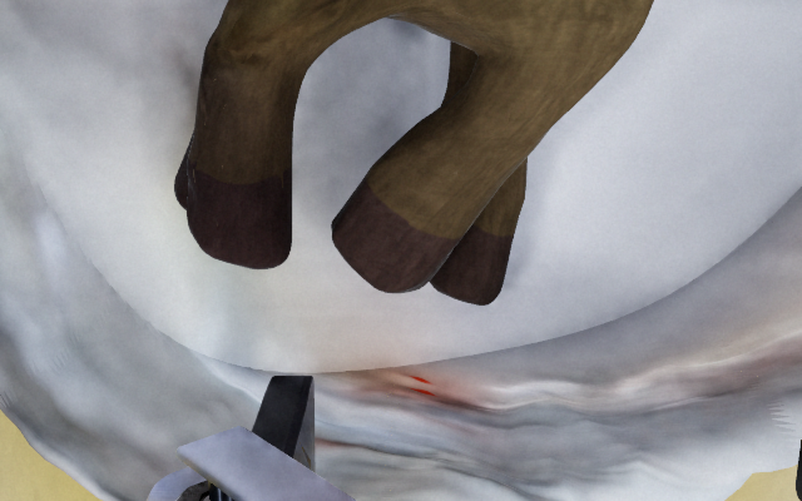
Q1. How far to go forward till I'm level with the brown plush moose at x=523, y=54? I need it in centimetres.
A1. 6.6 centimetres.

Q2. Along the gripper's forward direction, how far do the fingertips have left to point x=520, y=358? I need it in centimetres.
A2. 10.2 centimetres.

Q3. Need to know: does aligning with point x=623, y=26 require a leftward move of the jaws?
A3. No.

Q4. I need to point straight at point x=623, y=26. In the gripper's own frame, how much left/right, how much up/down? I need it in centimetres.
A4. 2.7 centimetres right, 6.6 centimetres up.

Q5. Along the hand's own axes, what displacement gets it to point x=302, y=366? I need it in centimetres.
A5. 5.9 centimetres left, 4.1 centimetres down, 11.1 centimetres forward.

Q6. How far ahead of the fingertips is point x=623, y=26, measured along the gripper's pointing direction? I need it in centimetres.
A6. 6.9 centimetres.

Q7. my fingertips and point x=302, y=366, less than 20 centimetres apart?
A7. Yes.

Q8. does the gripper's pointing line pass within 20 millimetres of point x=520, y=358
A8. No.

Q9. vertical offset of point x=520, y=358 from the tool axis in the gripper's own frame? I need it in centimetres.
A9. 3.5 centimetres down.

